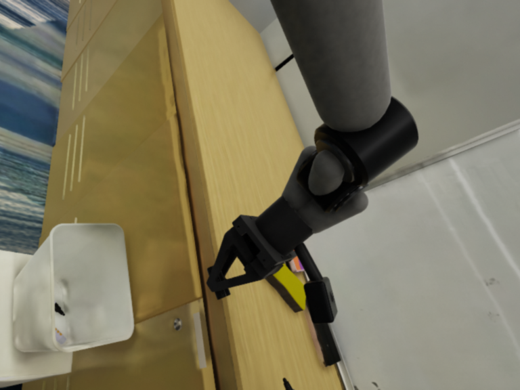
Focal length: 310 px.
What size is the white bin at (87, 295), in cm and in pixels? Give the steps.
Physical size: about 22.9 cm
Edge pixels: (73, 223), (73, 351)
Size in pixels = 351 - 223 = 128 px
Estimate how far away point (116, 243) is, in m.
0.68
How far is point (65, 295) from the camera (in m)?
0.70
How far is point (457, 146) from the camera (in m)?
0.58
